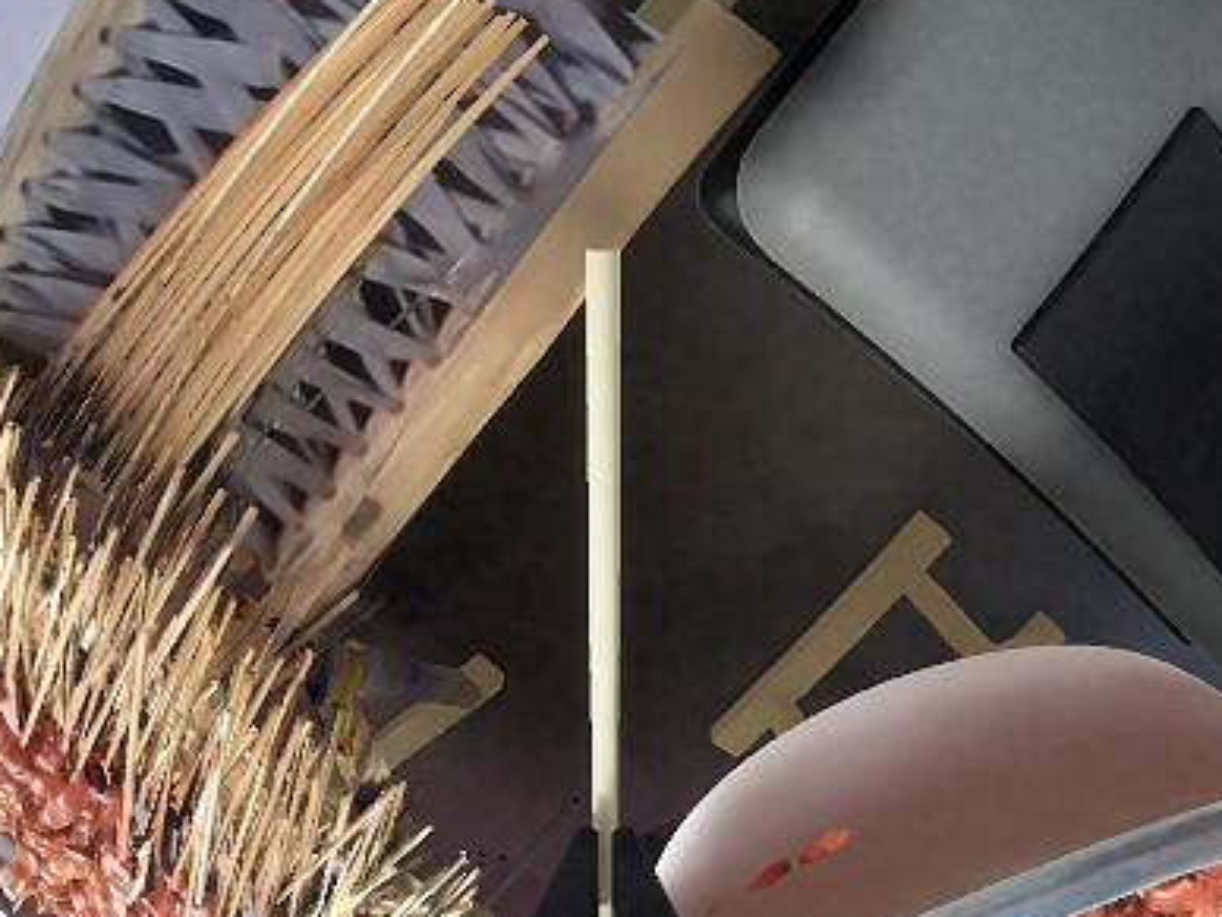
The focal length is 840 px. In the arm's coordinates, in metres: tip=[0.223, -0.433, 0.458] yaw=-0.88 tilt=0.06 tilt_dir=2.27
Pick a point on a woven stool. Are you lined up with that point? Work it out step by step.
Woven stool: at (581, 108)
Where the gripper would land: (651, 311)
Error right in the picture ≈ -0.021 m
Error up in the picture ≈ 0.115 m
Picture right, in the arm's axes = (cos(yaw), sin(yaw)) = (cos(-0.88), sin(-0.88)) = (0.637, -0.771)
Picture up, in the arm's axes = (-sin(yaw), cos(yaw)) = (0.771, 0.637)
Move = error right * picture right + error up * picture up = -0.021 * (0.637, -0.771) + 0.115 * (0.771, 0.637) = (0.075, 0.089) m
New position = tip + move = (0.223, -0.433) + (0.075, 0.089) = (0.298, -0.344) m
Distance to move = sqrt(0.075^2 + 0.089^2) = 0.116 m
Lined up (within 0.02 m)? 0.116 >= 0.02, so no
